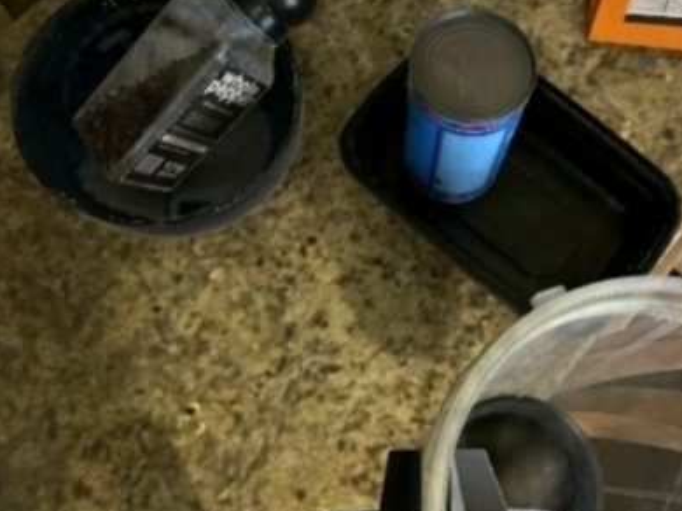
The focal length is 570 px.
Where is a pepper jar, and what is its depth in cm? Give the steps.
Position in the image: (180, 90)
Opposite edges: (100, 169), (245, 16)
Apparent size = √((245 − 100)² + (169 − 16)²) = 211 px
Real size ≈ 13.2 cm
Depth = focal length × real size ÷ apparent size = 570 × 13.2 ÷ 211 = 35.7 cm
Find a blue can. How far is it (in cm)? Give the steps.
Position in the image: (446, 158)
Opposite edges: (463, 202), (476, 8)
Apparent size = √((476 − 463)² + (202 − 8)²) = 194 px
Real size ≈ 12.7 cm
Depth = focal length × real size ÷ apparent size = 570 × 12.7 ÷ 194 = 37.3 cm
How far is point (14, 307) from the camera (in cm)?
39.2
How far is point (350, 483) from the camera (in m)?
0.378
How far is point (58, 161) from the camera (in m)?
0.375
